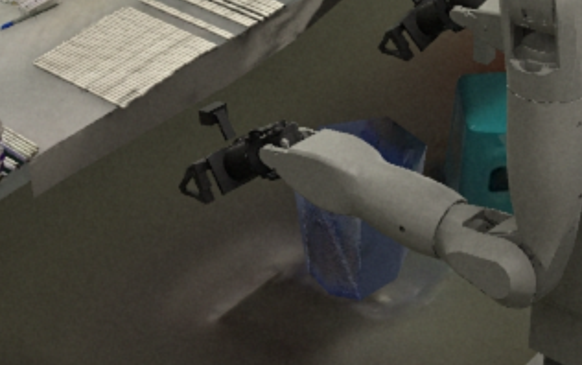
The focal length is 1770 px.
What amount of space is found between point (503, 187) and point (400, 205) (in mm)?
1279

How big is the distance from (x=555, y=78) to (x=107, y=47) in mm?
1136

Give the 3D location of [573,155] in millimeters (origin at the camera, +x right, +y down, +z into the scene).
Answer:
(372, -35, 2337)

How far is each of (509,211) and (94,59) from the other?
1.098 m

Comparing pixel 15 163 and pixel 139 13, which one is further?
pixel 139 13

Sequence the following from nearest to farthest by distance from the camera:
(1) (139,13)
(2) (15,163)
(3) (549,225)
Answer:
(3) (549,225) < (2) (15,163) < (1) (139,13)

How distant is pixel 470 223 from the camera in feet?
8.272

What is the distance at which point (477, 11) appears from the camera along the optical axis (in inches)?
117.42

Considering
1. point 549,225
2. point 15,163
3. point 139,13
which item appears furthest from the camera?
point 139,13

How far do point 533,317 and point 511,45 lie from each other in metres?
0.652

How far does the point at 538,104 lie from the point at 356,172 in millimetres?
387

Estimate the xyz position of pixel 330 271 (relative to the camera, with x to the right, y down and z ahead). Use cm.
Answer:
(8.2, 18.4, 366.7)

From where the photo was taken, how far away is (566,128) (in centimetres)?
231.4

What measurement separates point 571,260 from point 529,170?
37.7cm

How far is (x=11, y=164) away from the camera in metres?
2.905

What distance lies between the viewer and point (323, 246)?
142.98 inches

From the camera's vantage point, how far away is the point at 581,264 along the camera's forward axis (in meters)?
2.678

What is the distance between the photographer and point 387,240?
364.6cm

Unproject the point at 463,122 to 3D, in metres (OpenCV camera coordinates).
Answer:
(0.367, -0.128, 3.785)

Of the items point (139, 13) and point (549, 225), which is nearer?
point (549, 225)

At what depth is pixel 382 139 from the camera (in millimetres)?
3796

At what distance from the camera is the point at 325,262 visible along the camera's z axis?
12.017ft
